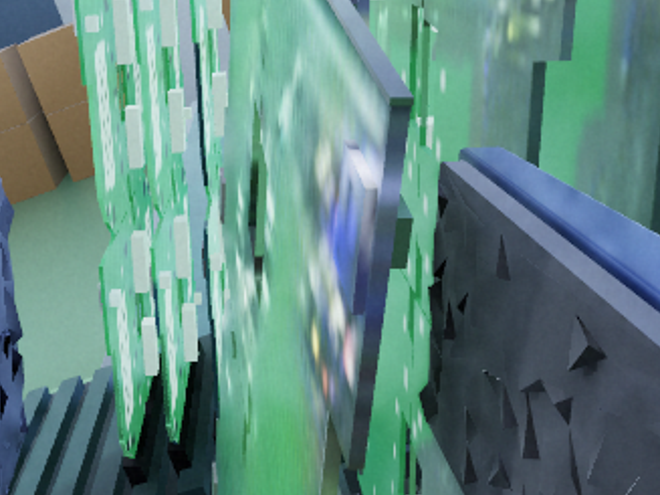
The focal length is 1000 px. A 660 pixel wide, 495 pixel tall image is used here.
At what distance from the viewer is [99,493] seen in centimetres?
32.8

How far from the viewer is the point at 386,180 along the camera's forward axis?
0.202 ft

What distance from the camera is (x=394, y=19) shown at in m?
0.199

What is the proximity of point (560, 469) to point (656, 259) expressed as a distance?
13 mm

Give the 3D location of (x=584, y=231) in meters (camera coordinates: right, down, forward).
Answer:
(0.015, -0.001, 0.065)

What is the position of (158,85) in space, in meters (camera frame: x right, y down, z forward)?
(-0.054, -0.049, 0.304)

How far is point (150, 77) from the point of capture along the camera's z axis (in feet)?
0.929

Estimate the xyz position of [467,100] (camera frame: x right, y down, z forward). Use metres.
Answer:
(0.018, -0.021, 0.145)

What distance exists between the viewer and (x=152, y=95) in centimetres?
28.7

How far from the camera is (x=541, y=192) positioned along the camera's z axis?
74mm

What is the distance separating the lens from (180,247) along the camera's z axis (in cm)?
34.1

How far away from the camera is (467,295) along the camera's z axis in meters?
0.080

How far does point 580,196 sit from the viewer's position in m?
0.073
